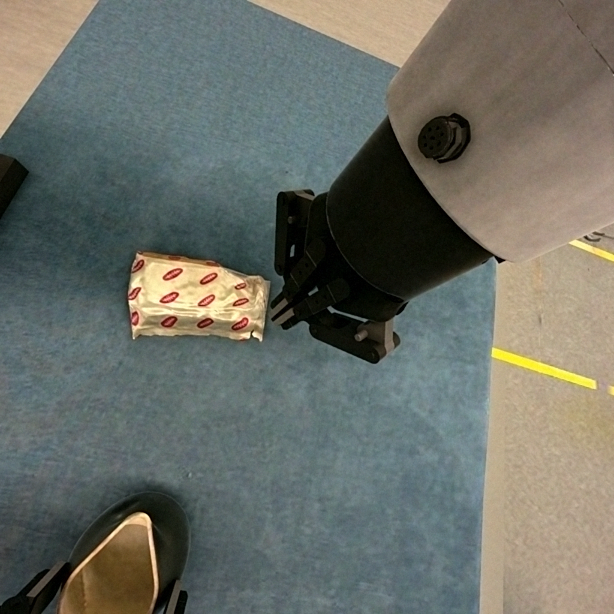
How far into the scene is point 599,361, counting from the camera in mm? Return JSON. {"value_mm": 1434}
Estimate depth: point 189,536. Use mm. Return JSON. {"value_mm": 248}
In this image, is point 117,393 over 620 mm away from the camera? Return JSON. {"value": false}
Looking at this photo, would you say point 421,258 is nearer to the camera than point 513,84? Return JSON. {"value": false}
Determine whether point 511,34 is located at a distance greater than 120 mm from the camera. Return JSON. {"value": false}
